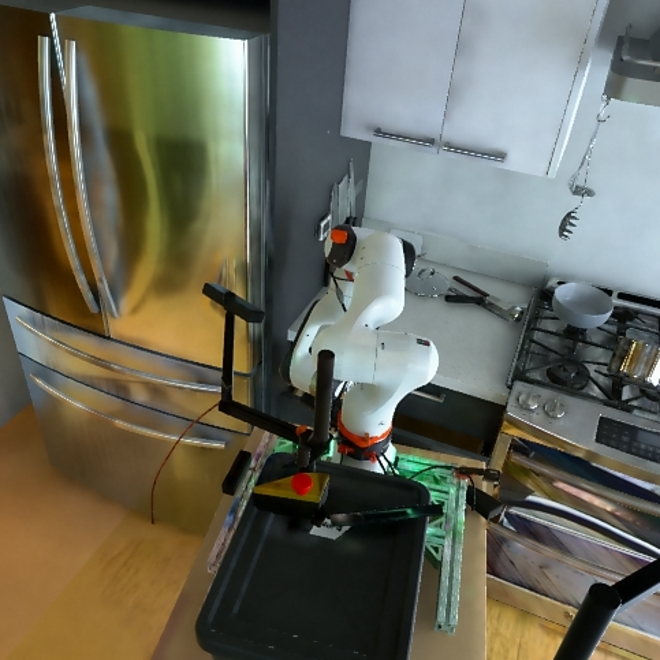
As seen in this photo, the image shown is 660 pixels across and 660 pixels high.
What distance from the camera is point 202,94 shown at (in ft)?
4.61

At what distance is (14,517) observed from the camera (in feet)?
7.87

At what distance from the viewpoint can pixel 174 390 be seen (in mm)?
1954

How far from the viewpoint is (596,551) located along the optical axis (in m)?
1.92

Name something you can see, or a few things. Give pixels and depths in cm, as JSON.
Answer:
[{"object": "drawer", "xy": [476, 413], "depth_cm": 188.5}, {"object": "refrigerator door", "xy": [142, 174], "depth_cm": 155.9}]

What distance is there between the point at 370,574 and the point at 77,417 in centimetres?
148.4

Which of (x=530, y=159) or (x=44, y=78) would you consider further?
(x=530, y=159)

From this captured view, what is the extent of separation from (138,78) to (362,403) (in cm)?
86.4

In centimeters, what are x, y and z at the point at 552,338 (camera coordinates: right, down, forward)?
(71.2, 2.7, 207.6)

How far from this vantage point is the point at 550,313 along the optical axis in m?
2.19

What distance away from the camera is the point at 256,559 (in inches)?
44.38

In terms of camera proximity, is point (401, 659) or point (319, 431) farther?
point (319, 431)

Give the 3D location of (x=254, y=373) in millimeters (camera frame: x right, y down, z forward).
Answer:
(-219, 128, 1870)

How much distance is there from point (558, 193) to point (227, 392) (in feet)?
4.49

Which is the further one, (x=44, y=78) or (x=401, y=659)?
(x=44, y=78)

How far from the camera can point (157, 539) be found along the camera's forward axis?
7.764 ft

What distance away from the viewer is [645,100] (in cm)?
144.6

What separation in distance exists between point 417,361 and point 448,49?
2.960 ft
